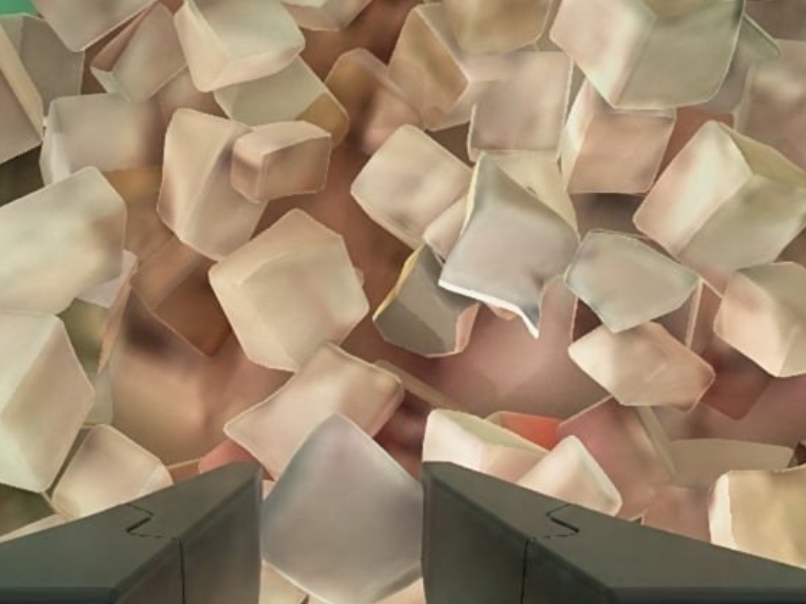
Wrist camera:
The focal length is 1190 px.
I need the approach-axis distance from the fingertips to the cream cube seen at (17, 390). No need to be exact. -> 6 centimeters
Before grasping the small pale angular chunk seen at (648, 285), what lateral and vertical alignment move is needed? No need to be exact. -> 5 centimeters right, then 1 centimeter up
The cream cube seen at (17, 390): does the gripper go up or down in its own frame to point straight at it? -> down
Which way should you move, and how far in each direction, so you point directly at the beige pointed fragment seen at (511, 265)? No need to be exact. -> 3 centimeters right, then 1 centimeter up
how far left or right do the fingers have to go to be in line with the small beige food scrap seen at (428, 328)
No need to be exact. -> 2 centimeters right
